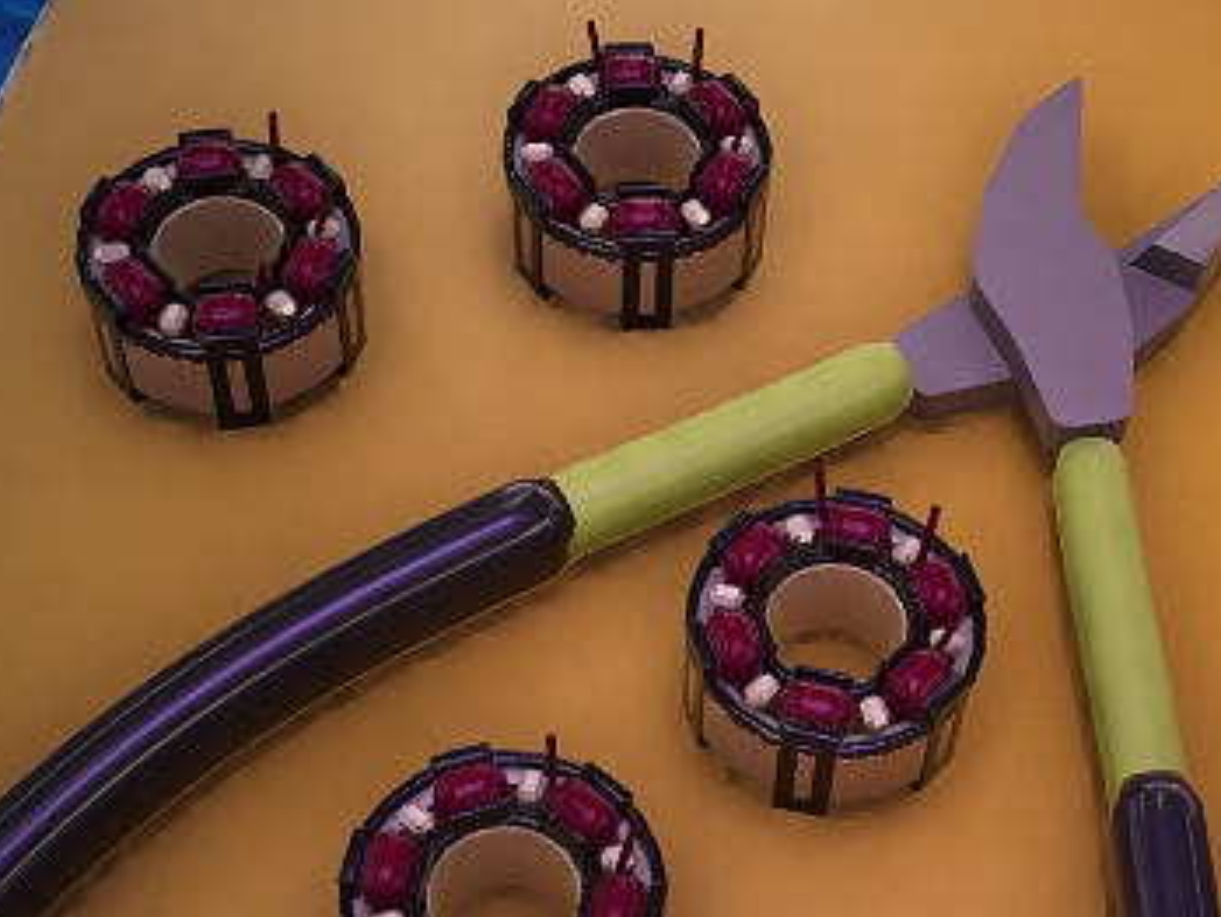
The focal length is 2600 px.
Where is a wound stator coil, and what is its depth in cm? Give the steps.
Pixel: (204, 344)
Opposite edges: (186, 133), (267, 423)
Size in pixels = √((267 - 186)² + (423 - 133)²) = 301 px
True size ≈ 3.0 cm
Distance from the camera = focal length × true size / size in pixels = 2600 × 3.0 / 301 = 25.9 cm
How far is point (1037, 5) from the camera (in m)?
0.290
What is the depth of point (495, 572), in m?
0.234
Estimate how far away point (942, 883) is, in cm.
23.0
